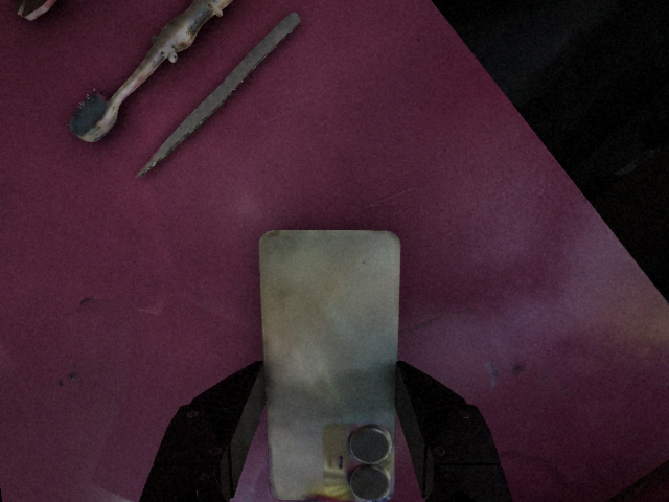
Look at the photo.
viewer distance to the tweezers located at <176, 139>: 210mm
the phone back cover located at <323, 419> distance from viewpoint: 203mm
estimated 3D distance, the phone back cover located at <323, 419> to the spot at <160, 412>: 128mm
